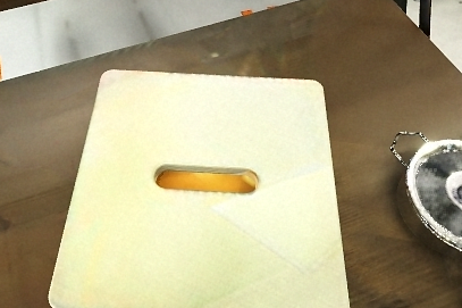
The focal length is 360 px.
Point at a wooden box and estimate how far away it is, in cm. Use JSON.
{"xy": [208, 127], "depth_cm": 22.3}
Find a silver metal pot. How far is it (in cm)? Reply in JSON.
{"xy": [441, 243], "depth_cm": 28.6}
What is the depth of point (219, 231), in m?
0.19
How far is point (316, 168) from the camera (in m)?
0.21
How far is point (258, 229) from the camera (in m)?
0.19
